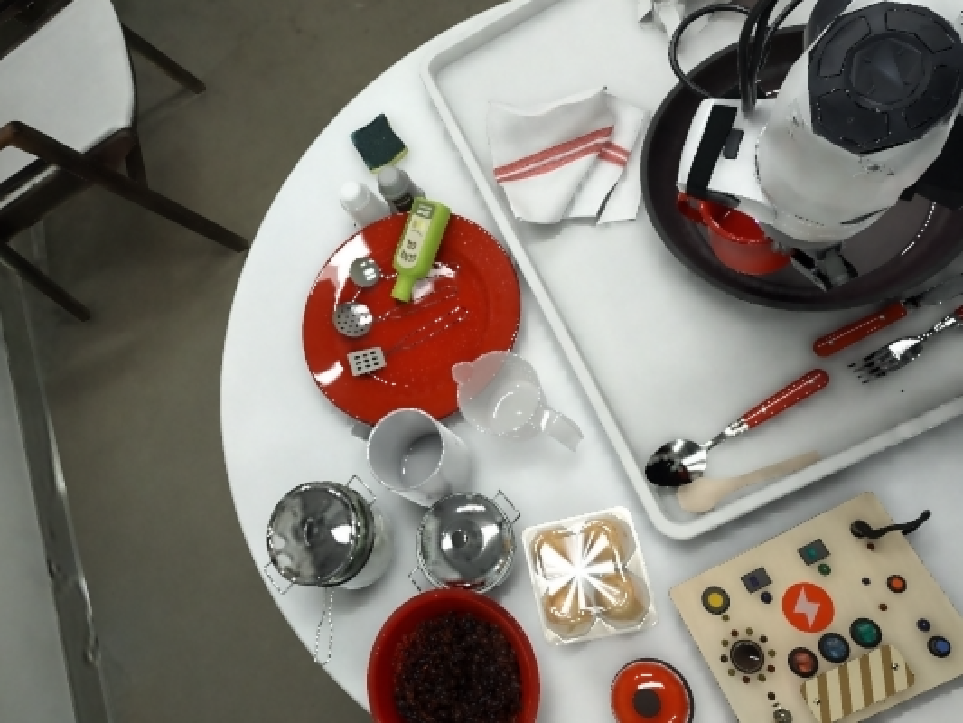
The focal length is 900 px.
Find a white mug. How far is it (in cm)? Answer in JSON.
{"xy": [421, 450], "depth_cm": 95.7}
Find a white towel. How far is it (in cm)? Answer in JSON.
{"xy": [539, 181], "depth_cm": 99.7}
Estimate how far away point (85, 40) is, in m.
1.916
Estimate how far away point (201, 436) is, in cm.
193.6
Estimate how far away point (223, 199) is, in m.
2.160
